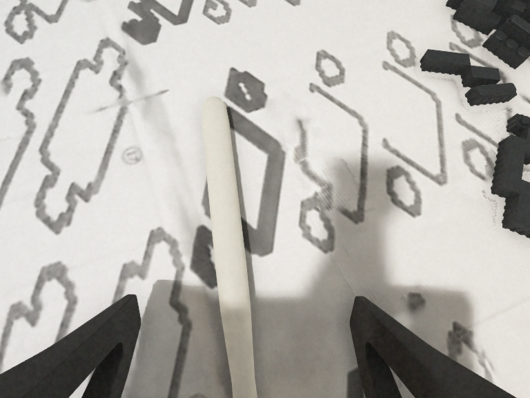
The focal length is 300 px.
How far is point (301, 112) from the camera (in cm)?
14.7
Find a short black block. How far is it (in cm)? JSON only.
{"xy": [511, 34], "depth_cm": 16.1}
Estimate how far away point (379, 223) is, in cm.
13.1
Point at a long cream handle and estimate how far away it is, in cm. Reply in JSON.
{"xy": [220, 128], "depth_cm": 13.1}
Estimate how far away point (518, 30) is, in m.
0.157
